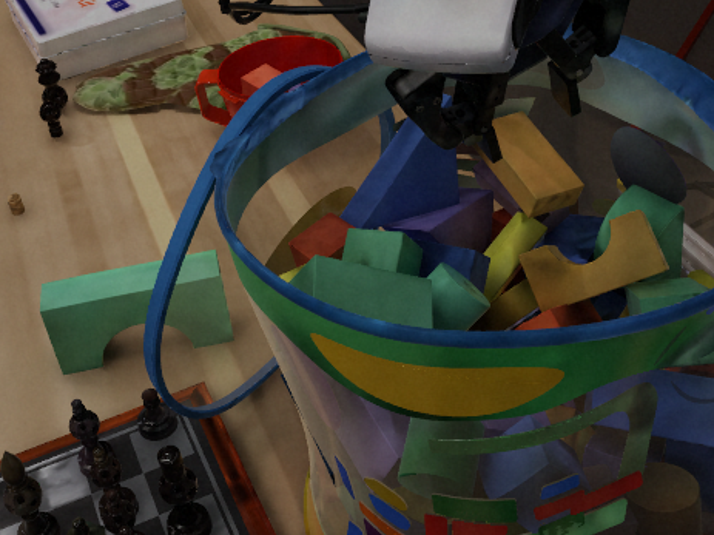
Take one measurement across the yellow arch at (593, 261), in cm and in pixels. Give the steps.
True span: about 7.6 cm
Edge pixels: (530, 286), (655, 238)
Span in pixels = sqrt((655 - 530)^2 + (286 - 238)^2) = 134 px
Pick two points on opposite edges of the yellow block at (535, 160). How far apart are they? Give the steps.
True span: about 4.3 cm
Edge pixels: (504, 185), (553, 146)
Span in pixels = sqrt((553 - 504)^2 + (185 - 146)^2) = 63 px
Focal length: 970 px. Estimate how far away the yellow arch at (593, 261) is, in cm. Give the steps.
Distance = focal length * true span / span in pixels = 970 * 7.6 / 134 = 55.0 cm
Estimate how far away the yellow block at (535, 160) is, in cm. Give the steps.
Distance = focal length * true span / span in pixels = 970 * 4.3 / 63 = 66.2 cm
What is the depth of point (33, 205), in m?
1.05
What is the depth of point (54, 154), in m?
1.13
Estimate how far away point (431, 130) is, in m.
0.54
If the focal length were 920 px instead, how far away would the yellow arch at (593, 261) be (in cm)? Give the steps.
Distance = focal length * true span / span in pixels = 920 * 7.6 / 134 = 52.2 cm
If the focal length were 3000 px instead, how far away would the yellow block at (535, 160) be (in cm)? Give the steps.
Distance = focal length * true span / span in pixels = 3000 * 4.3 / 63 = 204.8 cm
